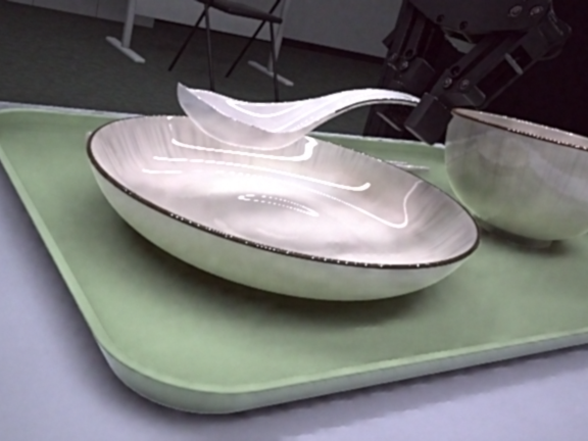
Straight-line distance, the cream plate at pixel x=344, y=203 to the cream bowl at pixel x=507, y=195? 9.3 centimetres.
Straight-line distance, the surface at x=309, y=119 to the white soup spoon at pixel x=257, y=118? 2.3 centimetres.
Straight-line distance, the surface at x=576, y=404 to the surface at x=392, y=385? 7.6 centimetres.
